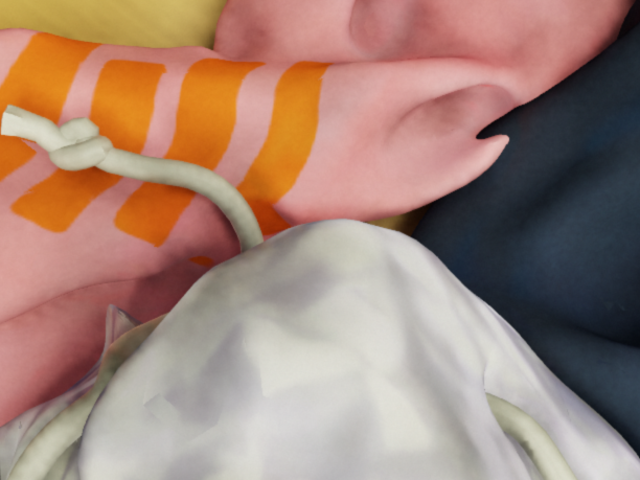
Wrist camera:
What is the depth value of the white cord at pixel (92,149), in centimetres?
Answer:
17.1 cm
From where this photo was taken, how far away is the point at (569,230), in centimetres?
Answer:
19.8 cm
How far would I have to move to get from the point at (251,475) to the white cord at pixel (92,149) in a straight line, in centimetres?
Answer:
8.7 cm
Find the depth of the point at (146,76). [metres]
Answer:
0.183 m
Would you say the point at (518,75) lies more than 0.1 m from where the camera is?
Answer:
yep
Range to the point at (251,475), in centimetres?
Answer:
11.6 cm
